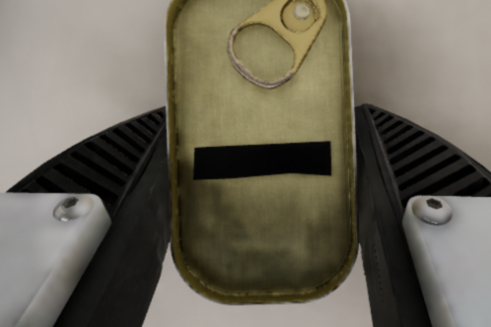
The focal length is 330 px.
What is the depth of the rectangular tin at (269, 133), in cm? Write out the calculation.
Real span ~ 5.6 cm
Opposite edges: (166, 137), (354, 131)
Span in pixels = sqrt((354 - 166)**2 + (137 - 131)**2) = 188 px
Depth = focal length * real span / span in pixels = 330 * 5.6 / 188 = 9.8 cm
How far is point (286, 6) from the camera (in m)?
0.102
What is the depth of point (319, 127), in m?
0.101
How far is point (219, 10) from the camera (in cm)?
10.3
